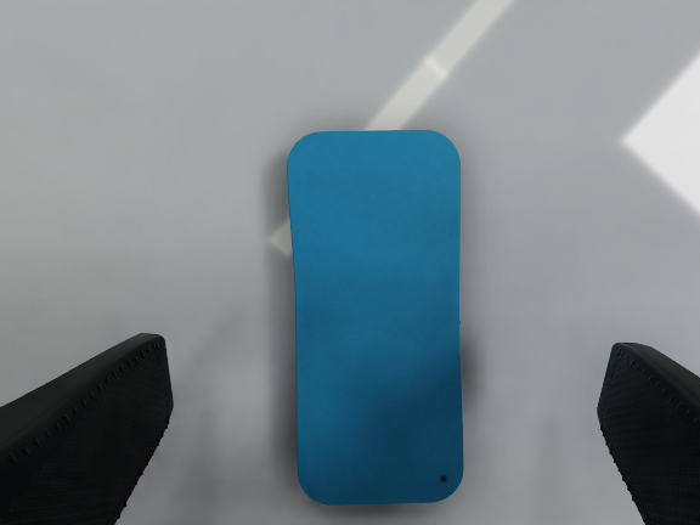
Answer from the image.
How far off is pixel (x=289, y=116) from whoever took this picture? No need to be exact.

6 in

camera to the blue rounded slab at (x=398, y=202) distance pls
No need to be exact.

6 in

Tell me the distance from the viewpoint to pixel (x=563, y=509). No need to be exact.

6 in

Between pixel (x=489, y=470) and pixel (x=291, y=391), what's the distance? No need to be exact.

3 in

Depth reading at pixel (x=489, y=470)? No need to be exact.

7 in

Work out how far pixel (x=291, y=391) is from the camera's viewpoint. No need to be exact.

7 in

